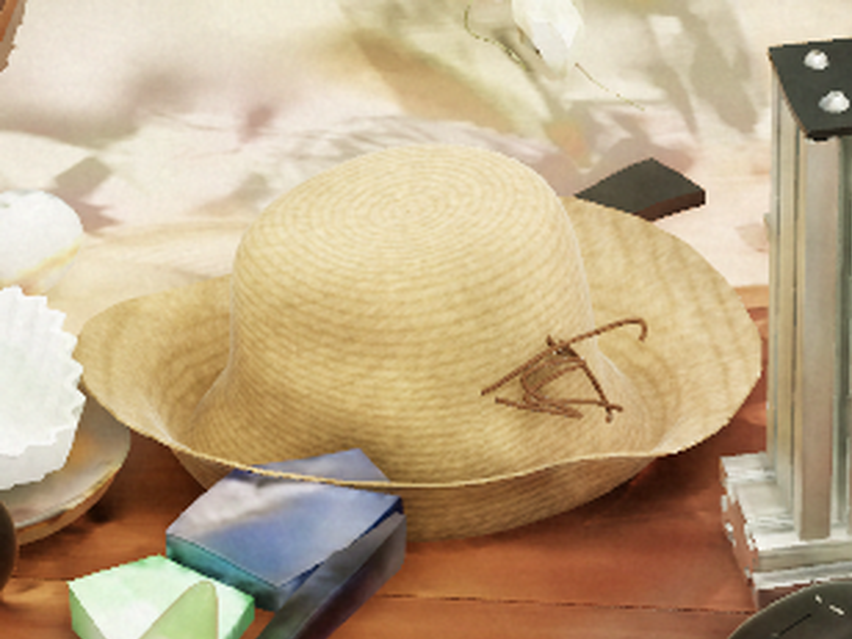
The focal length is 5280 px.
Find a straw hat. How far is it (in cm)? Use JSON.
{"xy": [319, 313], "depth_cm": 254.9}
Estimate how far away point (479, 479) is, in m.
2.549
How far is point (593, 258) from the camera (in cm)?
271.8
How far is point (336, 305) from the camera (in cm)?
254.5
